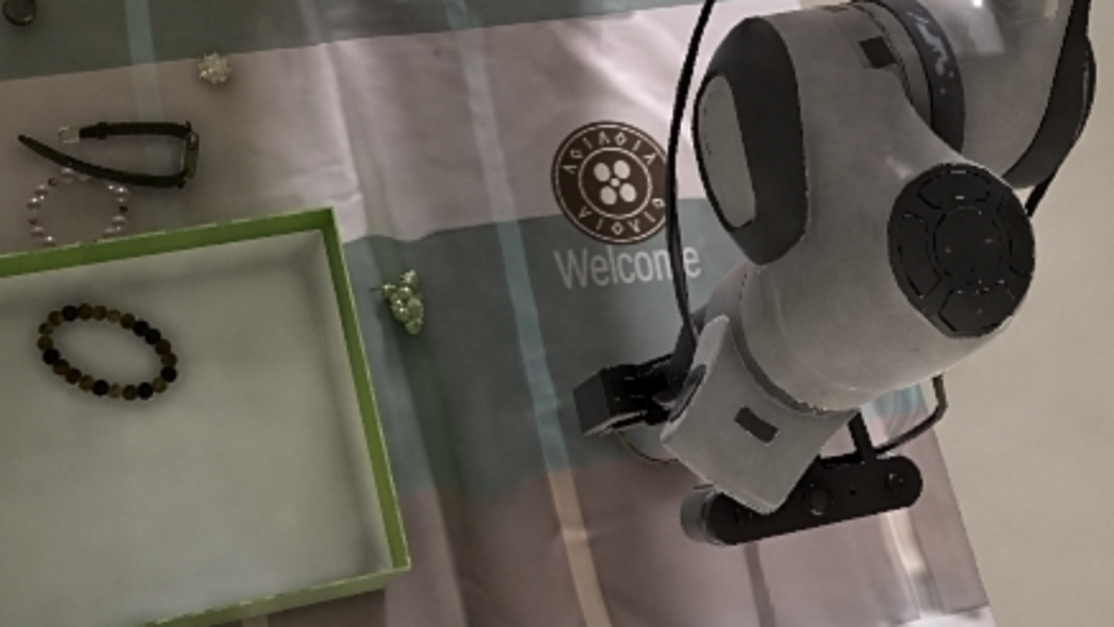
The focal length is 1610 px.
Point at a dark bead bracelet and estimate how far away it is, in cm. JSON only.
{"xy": [52, 360], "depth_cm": 90.7}
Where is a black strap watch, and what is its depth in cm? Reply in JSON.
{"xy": [133, 128], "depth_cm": 96.0}
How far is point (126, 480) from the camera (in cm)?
90.0
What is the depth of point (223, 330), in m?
0.942
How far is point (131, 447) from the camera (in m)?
0.907
